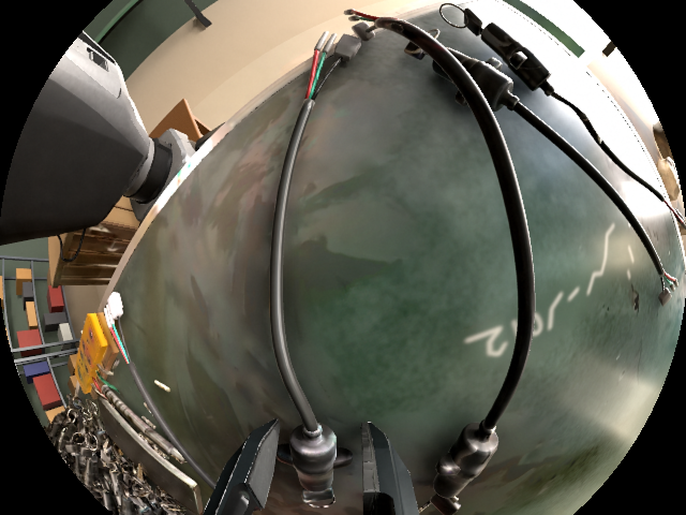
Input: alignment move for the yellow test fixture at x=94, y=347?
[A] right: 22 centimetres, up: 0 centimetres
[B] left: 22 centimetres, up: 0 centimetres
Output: [B] left: 22 centimetres, up: 0 centimetres
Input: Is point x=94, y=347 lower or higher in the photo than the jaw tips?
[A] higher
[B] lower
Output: [A] higher
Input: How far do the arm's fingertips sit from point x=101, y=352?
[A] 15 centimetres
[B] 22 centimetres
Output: [B] 22 centimetres
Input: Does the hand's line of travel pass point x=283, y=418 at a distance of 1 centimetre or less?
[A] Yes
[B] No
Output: [B] No
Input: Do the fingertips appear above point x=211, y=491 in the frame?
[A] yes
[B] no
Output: [A] yes
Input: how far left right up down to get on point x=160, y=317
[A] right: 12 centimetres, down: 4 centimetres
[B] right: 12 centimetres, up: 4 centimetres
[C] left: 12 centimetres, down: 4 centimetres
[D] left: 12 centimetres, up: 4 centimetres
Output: [D] left: 12 centimetres, up: 4 centimetres
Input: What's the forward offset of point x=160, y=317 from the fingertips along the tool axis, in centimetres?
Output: 3 centimetres
